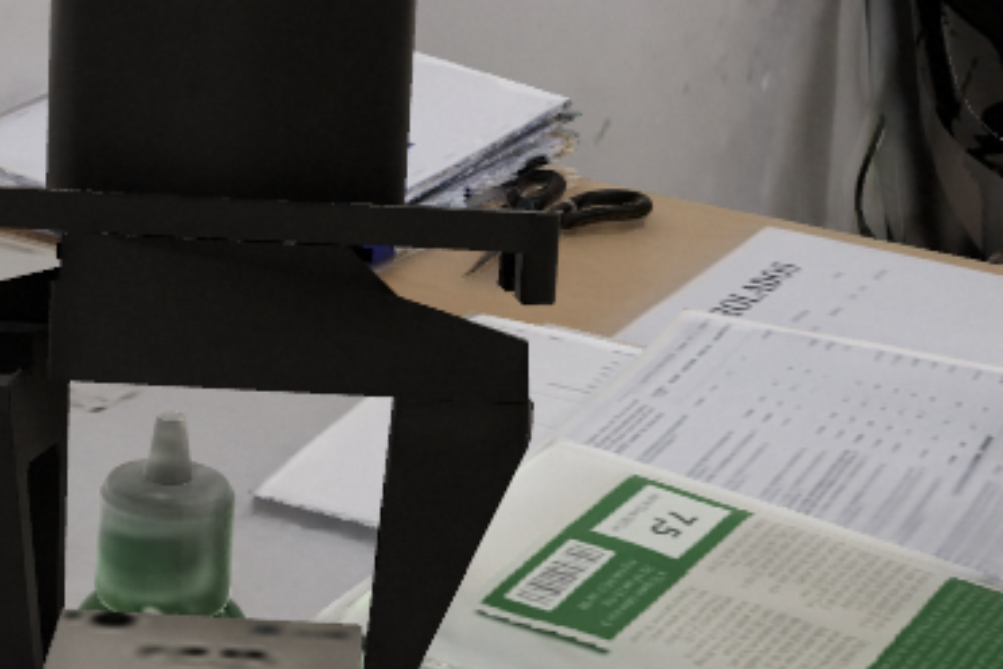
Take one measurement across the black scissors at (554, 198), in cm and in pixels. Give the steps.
Actual size ≈ 7.9 cm
Edges: (507, 186), (635, 219)
Size in pixels = √((635 − 507)² + (219 − 186)²) = 132 px
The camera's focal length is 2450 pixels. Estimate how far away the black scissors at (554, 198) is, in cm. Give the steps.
Depth = focal length × actual size ÷ size in pixels = 2450 × 7.9 ÷ 132 = 146.6 cm
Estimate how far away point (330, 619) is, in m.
0.660
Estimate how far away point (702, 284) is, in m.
1.318
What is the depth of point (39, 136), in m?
1.355
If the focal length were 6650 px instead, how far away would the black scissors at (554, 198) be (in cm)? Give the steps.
Depth = focal length × actual size ÷ size in pixels = 6650 × 7.9 ÷ 132 = 398.0 cm
